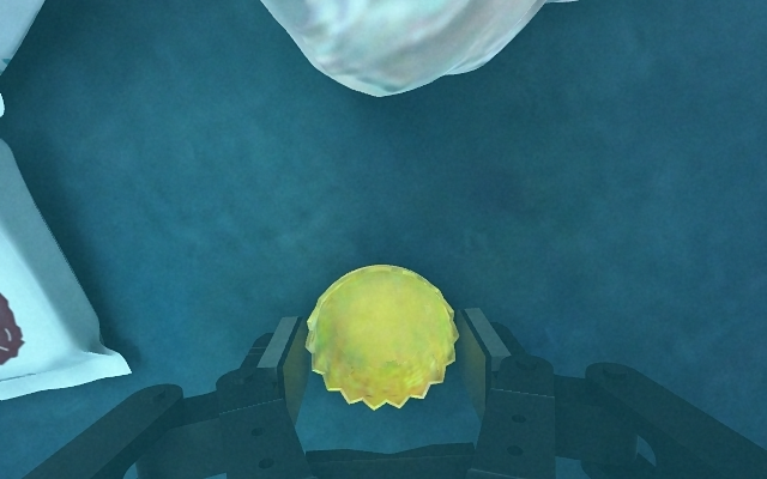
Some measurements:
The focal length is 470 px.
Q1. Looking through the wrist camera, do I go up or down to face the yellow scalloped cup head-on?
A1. down

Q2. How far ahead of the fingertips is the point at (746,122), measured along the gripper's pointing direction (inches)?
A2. 0.7

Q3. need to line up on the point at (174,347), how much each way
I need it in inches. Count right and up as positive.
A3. -3.0, -0.4

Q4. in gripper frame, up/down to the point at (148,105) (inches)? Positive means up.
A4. 3.0

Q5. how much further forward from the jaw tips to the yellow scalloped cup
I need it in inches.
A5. 0.5

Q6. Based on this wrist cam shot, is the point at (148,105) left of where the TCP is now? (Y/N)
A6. Y.

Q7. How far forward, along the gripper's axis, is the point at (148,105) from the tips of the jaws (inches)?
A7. 0.7

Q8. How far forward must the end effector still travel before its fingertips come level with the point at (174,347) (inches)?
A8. 0.7

